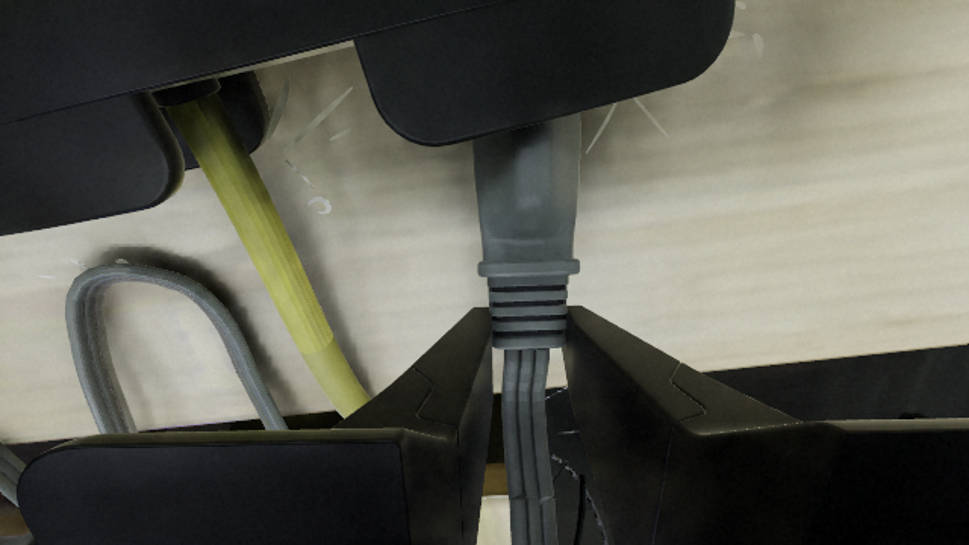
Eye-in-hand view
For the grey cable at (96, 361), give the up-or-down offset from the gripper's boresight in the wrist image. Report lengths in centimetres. down by 2.5 centimeters
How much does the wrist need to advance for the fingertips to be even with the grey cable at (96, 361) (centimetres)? around 2.5 centimeters
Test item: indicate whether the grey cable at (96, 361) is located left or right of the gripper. left
